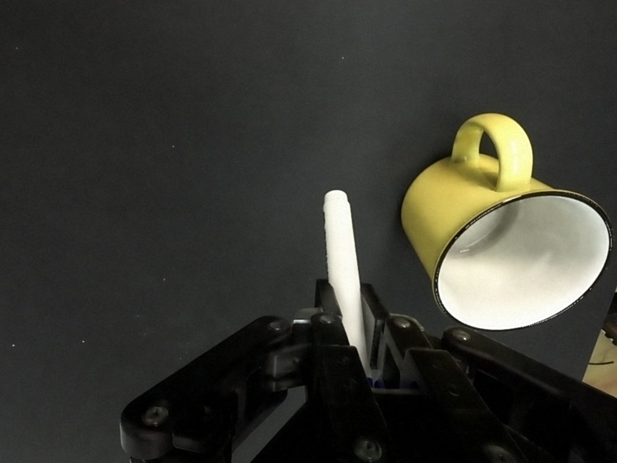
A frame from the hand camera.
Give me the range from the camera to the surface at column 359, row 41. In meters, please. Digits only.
0.214
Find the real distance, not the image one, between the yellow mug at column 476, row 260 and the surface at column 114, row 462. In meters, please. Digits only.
0.479
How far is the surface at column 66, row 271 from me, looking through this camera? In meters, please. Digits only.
0.285
